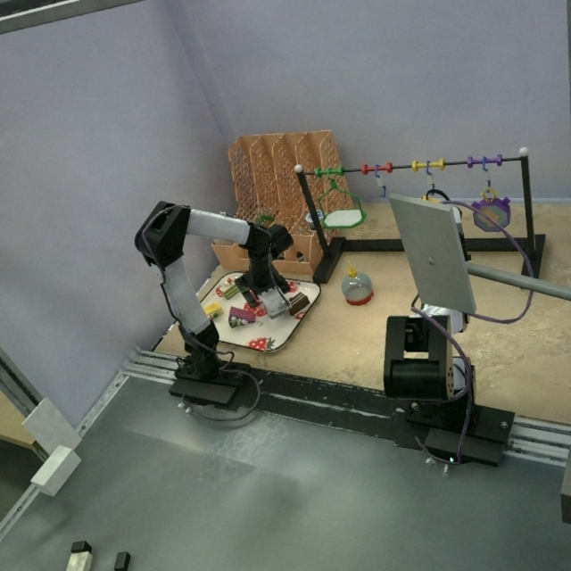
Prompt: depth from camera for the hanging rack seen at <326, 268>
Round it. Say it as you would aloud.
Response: six feet

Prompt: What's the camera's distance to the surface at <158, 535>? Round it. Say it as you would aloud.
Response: four feet

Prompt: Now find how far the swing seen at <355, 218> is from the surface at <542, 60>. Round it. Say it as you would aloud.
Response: two feet

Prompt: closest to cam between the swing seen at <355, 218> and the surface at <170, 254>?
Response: the surface at <170, 254>

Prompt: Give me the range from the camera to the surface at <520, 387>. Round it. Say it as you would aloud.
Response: four feet

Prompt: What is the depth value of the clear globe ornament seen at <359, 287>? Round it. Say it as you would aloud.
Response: five feet

